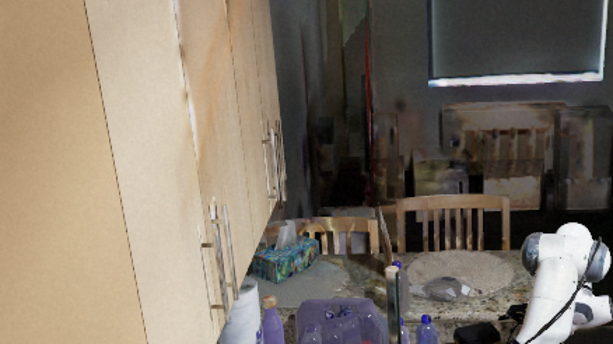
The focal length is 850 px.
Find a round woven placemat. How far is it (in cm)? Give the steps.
Location: (479, 271)
Edges: (411, 263), (510, 279)
Size in pixels = sqrt((510 - 411)**2 + (279 - 263)**2) = 100 px
Actual size ~ 37.4 cm
Distance from the camera = focal length * actual size / size in pixels = 850 * 37.4 / 100 = 317.9 cm
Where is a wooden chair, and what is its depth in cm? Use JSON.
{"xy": [307, 223], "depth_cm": 335.4}
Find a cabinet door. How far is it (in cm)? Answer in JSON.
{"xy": [244, 13], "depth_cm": 209.4}
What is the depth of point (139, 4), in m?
1.33
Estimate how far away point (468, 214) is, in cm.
351.7
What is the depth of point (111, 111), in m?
1.20
